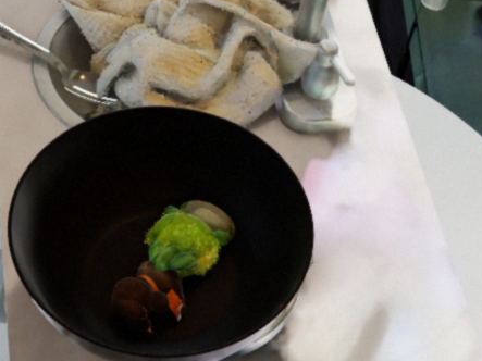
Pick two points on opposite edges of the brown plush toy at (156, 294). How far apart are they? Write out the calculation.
Physical size ≈ 4.2 cm
Edge pixels: (125, 319), (179, 277)
Apparent size = √((179 − 125)² + (319 − 277)²) = 68 px
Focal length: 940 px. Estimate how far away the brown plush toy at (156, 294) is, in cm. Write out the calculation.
Depth = focal length × physical size / apparent size = 940 × 4.2 / 68 = 58.1 cm
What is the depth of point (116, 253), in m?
0.589
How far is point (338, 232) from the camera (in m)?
0.668
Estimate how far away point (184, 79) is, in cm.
66.2
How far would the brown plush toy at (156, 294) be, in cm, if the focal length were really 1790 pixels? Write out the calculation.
Depth = focal length × physical size / apparent size = 1790 × 4.2 / 68 = 110.6 cm
